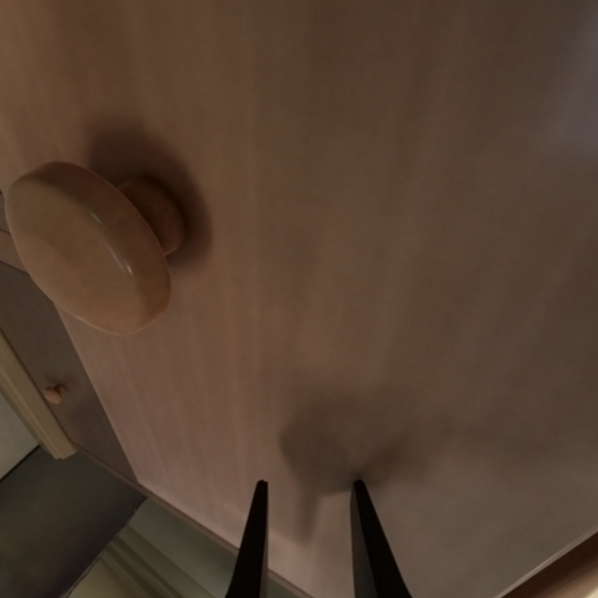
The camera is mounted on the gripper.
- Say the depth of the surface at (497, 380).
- 2.9 inches.
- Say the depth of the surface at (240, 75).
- 2.5 inches.
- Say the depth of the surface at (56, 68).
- 3.1 inches.
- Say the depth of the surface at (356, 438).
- 4.2 inches.
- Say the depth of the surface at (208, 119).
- 2.8 inches.
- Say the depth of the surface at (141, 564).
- 52.0 inches.
